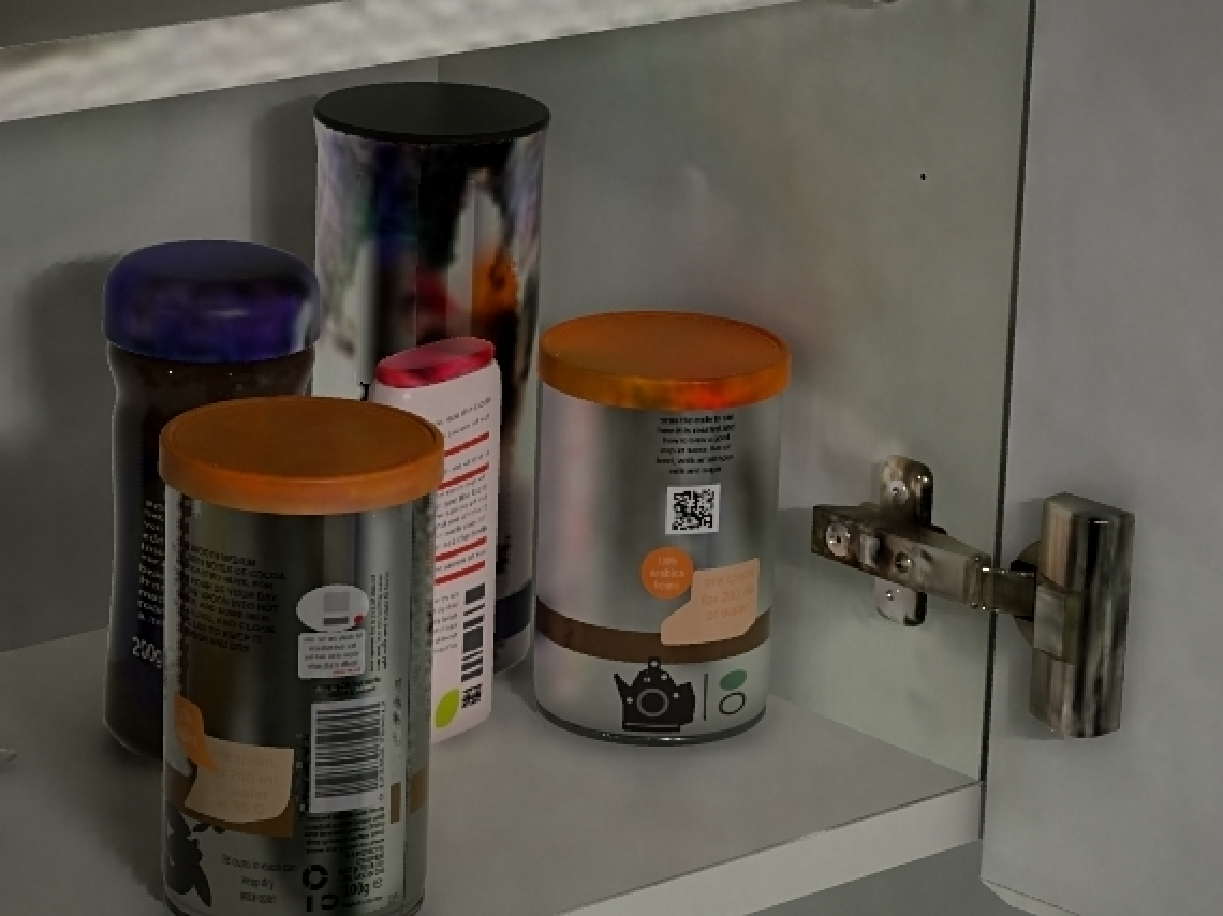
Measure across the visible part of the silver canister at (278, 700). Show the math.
Real size ~ 7.1 cm
Edges: (163, 699), (431, 702)
Size in the image = sqrt((431 - 163)**2 + (702 - 699)**2) = 268 px
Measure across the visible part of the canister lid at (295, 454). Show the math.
Real size ~ 7.5 cm
Edges: (158, 454), (444, 454)
Size in the image = 444 - 158 = 286 px
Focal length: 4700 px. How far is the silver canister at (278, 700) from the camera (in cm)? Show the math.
Distance = focal length * real size / size in the image = 4700 * 7.1 / 268 = 124.5 cm
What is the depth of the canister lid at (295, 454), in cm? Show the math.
Distance = focal length * real size / size in the image = 4700 * 7.5 / 286 = 123.3 cm
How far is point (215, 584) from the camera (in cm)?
123.1
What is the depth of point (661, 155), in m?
1.453
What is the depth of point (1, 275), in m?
1.429
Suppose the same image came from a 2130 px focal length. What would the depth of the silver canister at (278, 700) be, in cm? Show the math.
Distance = focal length * real size / size in the image = 2130 * 7.1 / 268 = 56.4 cm
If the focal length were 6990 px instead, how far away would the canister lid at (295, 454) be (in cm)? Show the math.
Distance = focal length * real size / size in the image = 6990 * 7.5 / 286 = 183.3 cm
